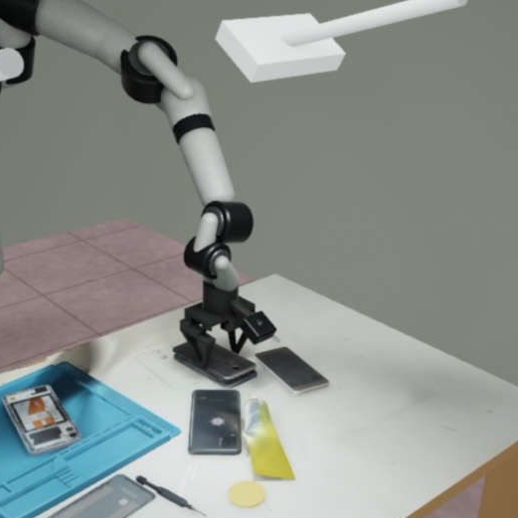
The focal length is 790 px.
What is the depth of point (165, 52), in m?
1.230
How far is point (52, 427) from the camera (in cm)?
115.8
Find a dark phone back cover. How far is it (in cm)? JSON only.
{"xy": [216, 358], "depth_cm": 131.8}
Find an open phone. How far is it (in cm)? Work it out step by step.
Position in the image: (46, 418)
Endpoints: (16, 431), (63, 407)
Apparent size = sqrt((63 - 16)**2 + (431 - 407)**2) = 53 px
True size ~ 8.1 cm
Distance = focal length * true size / apparent size = 790 * 8.1 / 53 = 120.7 cm
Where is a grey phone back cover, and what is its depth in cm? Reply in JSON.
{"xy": [117, 503], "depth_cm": 102.6}
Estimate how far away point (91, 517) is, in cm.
100.1
